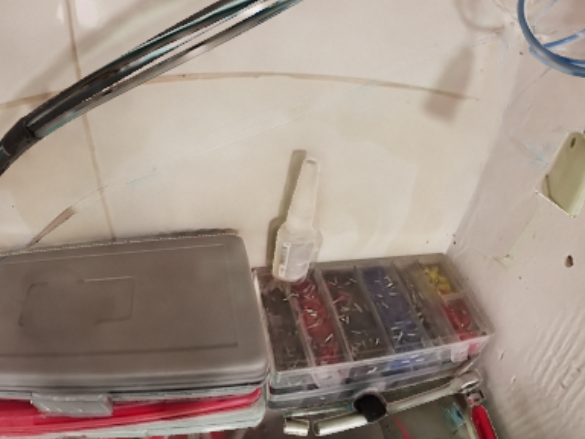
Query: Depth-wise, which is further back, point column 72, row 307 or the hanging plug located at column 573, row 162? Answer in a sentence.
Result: Of point column 72, row 307 and the hanging plug located at column 573, row 162, the camera is farther from point column 72, row 307.
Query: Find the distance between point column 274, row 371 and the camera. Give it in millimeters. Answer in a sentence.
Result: Point column 274, row 371 has a depth from the camera of 239mm.
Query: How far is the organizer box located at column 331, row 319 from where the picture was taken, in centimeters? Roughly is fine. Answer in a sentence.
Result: The camera sees the organizer box located at column 331, row 319 at a depth of 28cm.
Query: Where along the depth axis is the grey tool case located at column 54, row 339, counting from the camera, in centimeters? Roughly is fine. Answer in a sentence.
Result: The grey tool case located at column 54, row 339 sits 17cm from the camera.
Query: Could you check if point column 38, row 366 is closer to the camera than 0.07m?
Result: Nope
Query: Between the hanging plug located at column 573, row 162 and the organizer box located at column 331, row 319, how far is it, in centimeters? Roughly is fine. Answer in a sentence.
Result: A string stretched from the organizer box located at column 331, row 319 to the hanging plug located at column 573, row 162 would measure 20cm.
